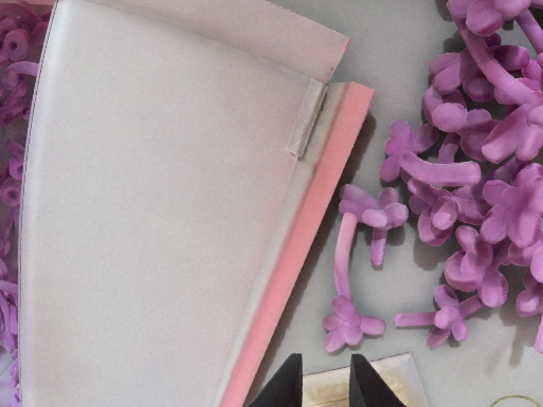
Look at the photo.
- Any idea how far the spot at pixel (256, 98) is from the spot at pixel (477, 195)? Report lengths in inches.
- ~4.2 in
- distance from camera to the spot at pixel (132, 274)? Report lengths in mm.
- ~204 mm
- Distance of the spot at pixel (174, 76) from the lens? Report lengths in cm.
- ~17.1 cm
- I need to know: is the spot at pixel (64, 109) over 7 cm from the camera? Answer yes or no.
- yes
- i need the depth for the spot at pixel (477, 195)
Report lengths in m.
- ~0.162 m
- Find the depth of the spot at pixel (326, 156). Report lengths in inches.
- ~7.6 in
